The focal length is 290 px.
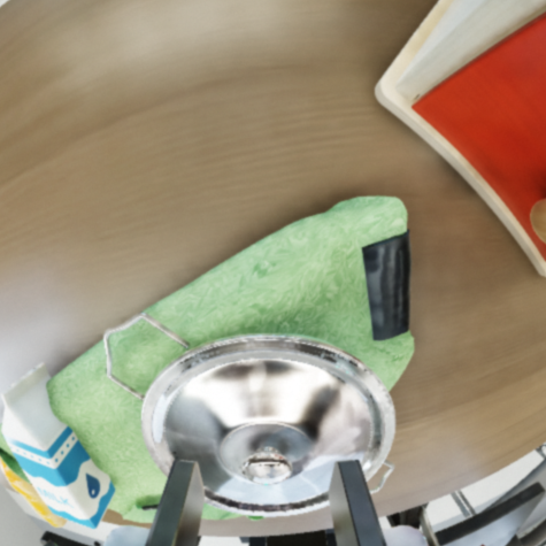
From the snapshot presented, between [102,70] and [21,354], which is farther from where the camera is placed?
[21,354]

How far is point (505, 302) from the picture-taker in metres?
0.126

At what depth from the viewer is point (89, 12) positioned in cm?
9.2

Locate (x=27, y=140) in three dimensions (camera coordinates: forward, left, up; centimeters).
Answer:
(10.6, 13.2, 7.2)

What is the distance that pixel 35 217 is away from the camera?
0.114 meters

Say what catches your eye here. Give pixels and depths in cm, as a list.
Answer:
- silver pot lid (285, 402): 9.0 cm
- wooden chest (418, 68): 7.6 cm
- metal pot (139, 315): 9.2 cm

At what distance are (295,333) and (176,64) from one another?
0.127 meters

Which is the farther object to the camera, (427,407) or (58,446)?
(427,407)

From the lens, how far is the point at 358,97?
0.351ft

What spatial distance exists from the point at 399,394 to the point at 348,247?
0.310 feet

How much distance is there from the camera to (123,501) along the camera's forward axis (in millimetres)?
152

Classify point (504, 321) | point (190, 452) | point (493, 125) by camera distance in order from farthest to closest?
1. point (504, 321)
2. point (190, 452)
3. point (493, 125)

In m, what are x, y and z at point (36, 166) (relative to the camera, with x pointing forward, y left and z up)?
(0.109, 0.123, 0.056)

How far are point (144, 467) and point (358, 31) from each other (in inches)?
10.10

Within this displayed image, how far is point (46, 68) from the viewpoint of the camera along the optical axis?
0.321ft

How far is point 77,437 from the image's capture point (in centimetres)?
11.9

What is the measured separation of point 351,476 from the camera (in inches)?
2.71

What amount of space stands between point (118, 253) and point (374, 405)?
12.2cm
